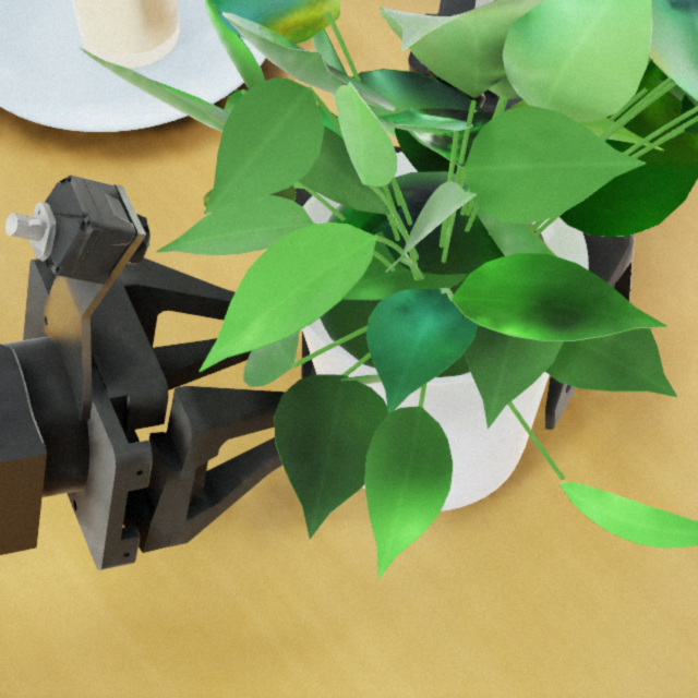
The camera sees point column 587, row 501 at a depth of seventy-two centimetres.
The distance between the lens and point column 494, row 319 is sixty-six centimetres.
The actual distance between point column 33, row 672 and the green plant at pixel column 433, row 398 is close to nineteen centimetres.
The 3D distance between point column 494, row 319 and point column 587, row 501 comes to nine centimetres.
